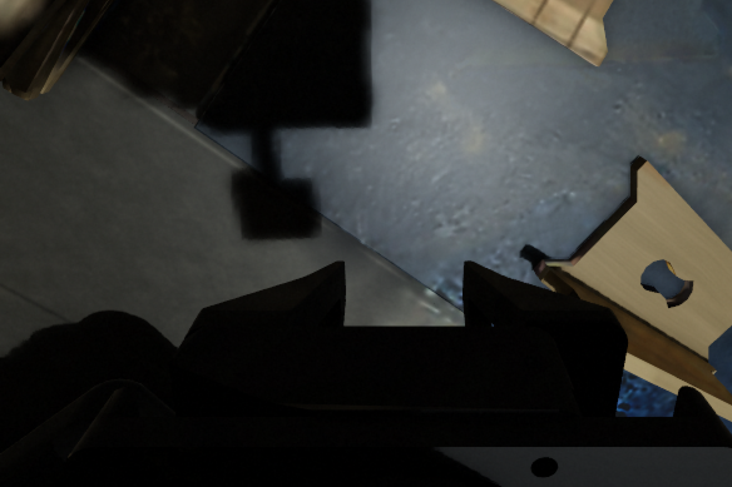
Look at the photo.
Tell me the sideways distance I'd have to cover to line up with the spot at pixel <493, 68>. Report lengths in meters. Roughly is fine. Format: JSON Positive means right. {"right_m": 0.05}
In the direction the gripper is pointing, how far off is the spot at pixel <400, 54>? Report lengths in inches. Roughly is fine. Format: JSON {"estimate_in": 7}
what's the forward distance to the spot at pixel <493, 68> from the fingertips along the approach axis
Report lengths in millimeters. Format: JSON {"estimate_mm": 174}
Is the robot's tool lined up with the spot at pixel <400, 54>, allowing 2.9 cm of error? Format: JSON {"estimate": false}
